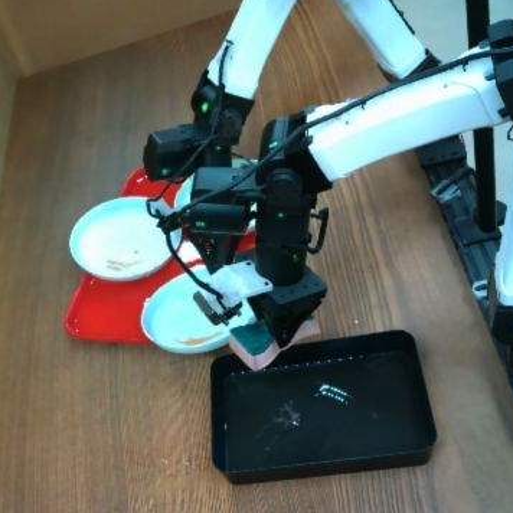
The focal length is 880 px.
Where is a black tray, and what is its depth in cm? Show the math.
Location: (366, 378)
Edge pixels: (210, 419), (427, 395)
Apparent span = sqrt((427 - 210)^2 + (419 - 395)^2) = 218 px
True span ≈ 27.0 cm
Depth = focal length * true span / apparent span = 880 * 27.0 / 218 = 109.0 cm
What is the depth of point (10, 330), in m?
1.40
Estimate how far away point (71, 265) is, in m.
1.47
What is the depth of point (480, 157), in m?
1.14
